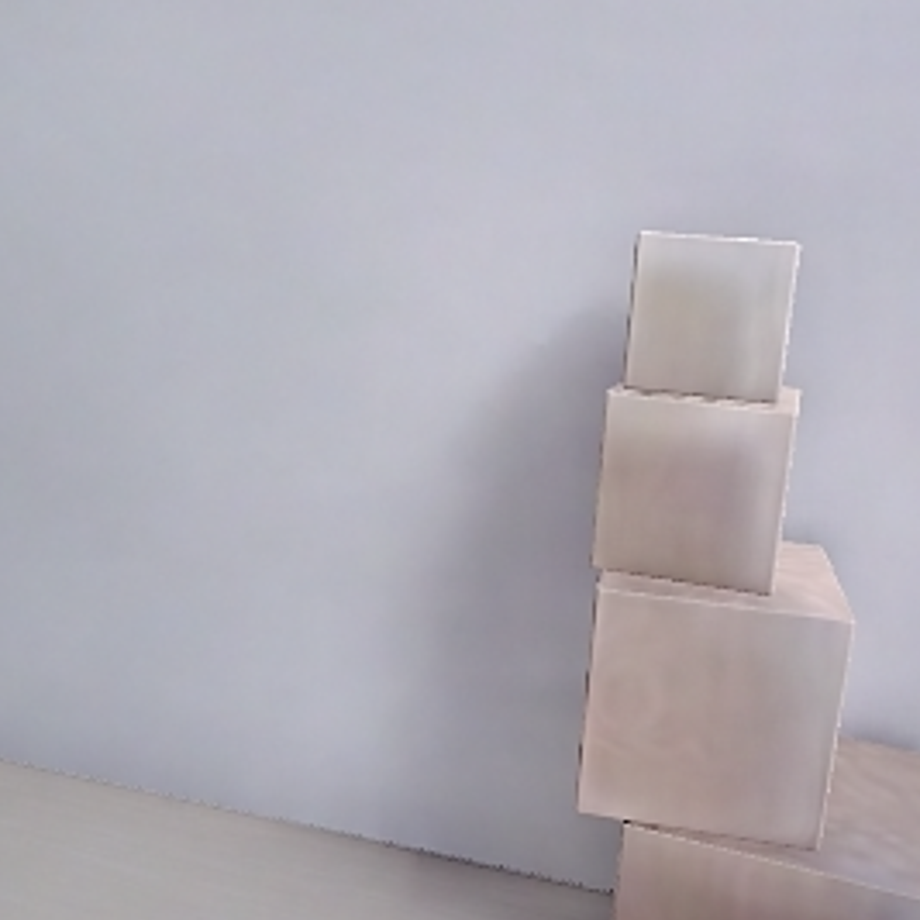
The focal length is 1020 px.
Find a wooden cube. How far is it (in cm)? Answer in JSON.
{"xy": [711, 711], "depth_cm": 25.9}
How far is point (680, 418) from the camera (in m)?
0.256
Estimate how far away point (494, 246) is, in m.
0.330
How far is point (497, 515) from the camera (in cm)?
34.9
